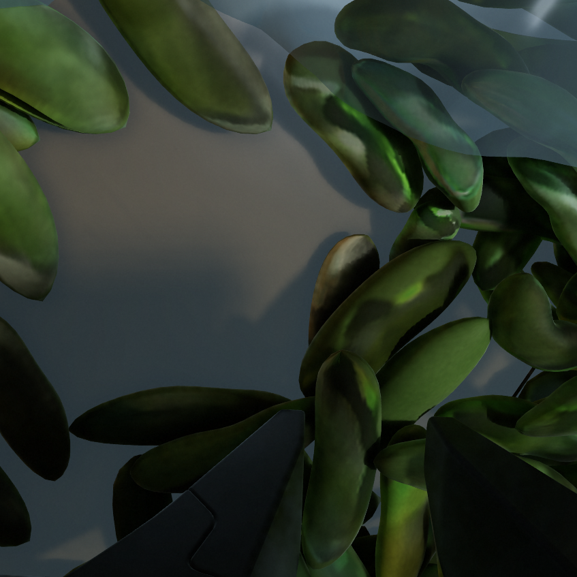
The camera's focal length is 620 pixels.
Question: gap between jaw tips and the green elongated plant near <347, 475>?
(1) 2.8 cm (2) 5.4 cm (3) 1.5 cm
Answer: 1

Question: How far forward along the tool axis does pixel <554, 394> sit relative to the gripper's fingertips?
Answer: 1.8 cm

Question: depth of pixel <233, 48>
(1) 20.9 cm (2) 10.8 cm (3) 78.1 cm (4) 40.4 cm
Answer: 2

Question: What does the arm have to do, in the gripper's frame, to bring its fingertips to pixel <391, 209>?
(1) right 0.8 cm, then up 3.4 cm, then forward 3.6 cm (2) right 0.8 cm, then down 3.4 cm, then forward 3.6 cm
Answer: 1

